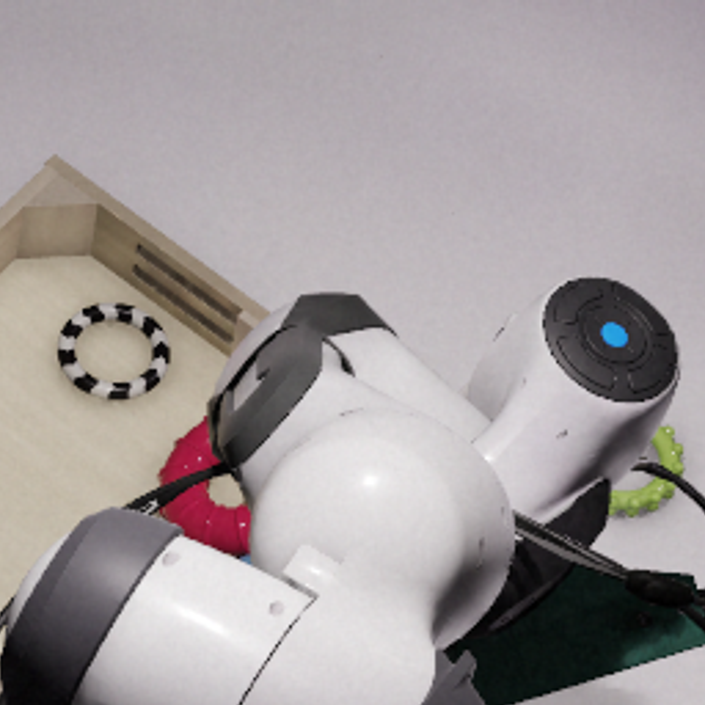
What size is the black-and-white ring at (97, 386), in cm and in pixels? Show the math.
Actual size ≈ 6.0 cm
Edges: (57, 352), (170, 352)
Apparent size = 170 - 57 = 113 px
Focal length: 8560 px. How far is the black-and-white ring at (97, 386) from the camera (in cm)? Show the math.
Depth = focal length · actual size / apparent size = 8560 · 6.0 / 113 = 454.5 cm
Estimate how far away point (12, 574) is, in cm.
448.2
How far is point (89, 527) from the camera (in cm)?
359.4
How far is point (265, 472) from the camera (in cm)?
376.8
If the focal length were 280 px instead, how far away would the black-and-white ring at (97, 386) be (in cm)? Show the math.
Depth = focal length · actual size / apparent size = 280 · 6.0 / 113 = 14.9 cm
